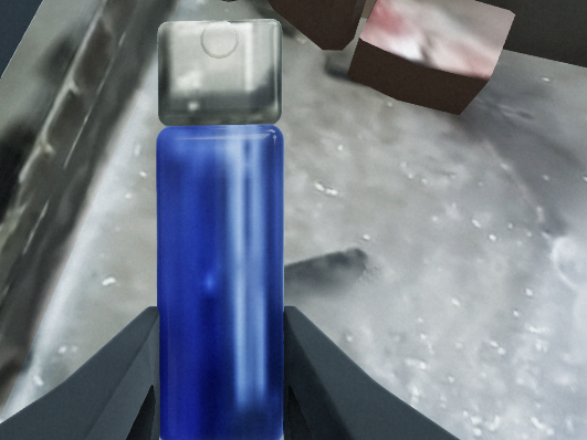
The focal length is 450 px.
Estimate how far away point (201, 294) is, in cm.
8.3
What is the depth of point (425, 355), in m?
0.166
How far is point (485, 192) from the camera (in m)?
0.184
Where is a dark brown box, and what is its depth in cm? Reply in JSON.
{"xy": [446, 49], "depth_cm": 17.4}
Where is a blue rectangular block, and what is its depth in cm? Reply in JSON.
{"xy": [227, 76], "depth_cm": 8.2}
